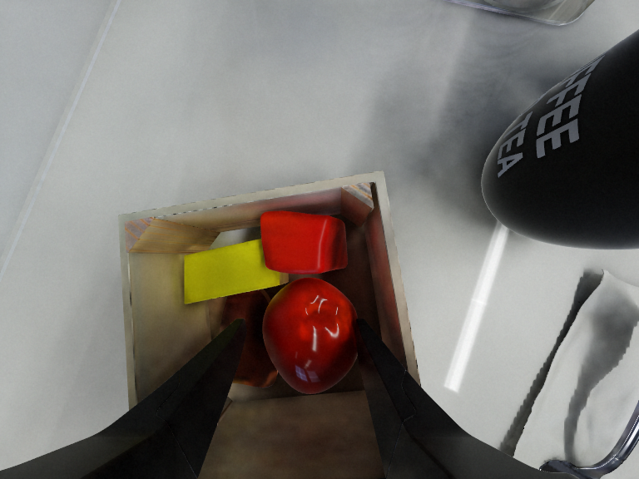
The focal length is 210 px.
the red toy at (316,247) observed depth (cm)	11.3
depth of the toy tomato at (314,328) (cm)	9.9
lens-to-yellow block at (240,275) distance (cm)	12.6
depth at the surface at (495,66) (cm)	15.7
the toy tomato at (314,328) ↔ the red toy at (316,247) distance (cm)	4.1
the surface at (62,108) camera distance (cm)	18.5
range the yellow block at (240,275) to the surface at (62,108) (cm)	23.4
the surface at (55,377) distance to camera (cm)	16.7
